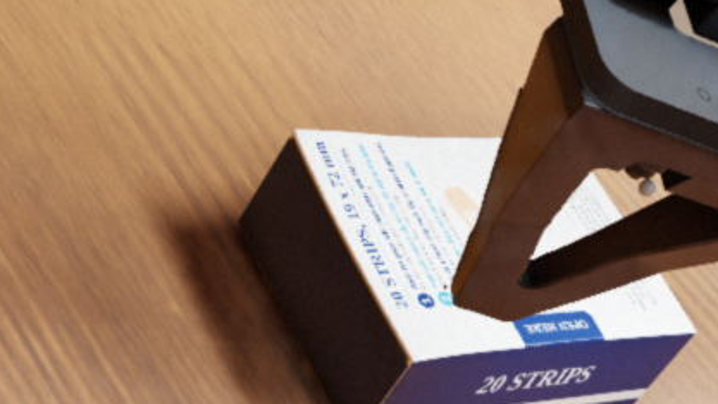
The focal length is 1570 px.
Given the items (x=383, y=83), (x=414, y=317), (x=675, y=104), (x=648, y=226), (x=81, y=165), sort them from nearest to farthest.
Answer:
(x=675, y=104), (x=648, y=226), (x=414, y=317), (x=81, y=165), (x=383, y=83)

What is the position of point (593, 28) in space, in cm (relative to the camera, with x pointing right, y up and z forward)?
(3.6, 2.7, 23.9)

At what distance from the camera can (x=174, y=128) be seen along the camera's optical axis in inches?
18.57

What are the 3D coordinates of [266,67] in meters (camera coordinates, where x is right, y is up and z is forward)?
(-0.030, 0.044, 0.514)

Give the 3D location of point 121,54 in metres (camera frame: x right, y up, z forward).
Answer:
(-0.073, 0.045, 0.485)

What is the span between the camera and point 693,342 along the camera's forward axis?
1.691 ft

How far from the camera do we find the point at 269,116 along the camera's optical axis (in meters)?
0.497

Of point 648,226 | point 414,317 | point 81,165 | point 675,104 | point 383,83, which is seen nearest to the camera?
point 675,104

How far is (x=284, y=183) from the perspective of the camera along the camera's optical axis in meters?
0.435

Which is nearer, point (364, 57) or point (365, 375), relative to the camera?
point (365, 375)

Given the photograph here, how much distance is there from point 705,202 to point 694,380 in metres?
0.251

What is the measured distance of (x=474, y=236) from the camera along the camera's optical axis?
0.292 metres

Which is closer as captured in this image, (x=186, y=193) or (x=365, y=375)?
(x=365, y=375)

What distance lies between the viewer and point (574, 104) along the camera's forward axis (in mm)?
238

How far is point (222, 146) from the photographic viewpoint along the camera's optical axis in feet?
1.561

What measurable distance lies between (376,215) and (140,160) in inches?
2.97

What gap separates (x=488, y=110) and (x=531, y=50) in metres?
0.055

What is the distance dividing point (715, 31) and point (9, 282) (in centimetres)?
21.2

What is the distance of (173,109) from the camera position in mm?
478

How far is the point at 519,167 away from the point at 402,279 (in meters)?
0.151

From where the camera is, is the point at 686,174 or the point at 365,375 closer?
the point at 686,174

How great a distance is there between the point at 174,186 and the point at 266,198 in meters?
0.029

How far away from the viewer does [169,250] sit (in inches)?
17.08
